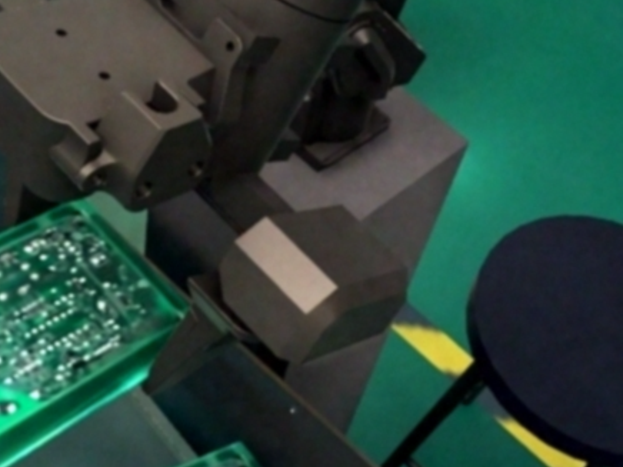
**Question:** If you measured straight from the spot at pixel (192, 219) to the spot at pixel (392, 109) with a ruler, what would you get?
**Answer:** 5.8 inches

**Question:** The spot at pixel (192, 219) vs the spot at pixel (140, 187): is the first one nearer the camera? (yes/no)
**Answer:** No

**Question:** Let me know the depth of the spot at pixel (443, 167).
**Answer:** 25.6 inches

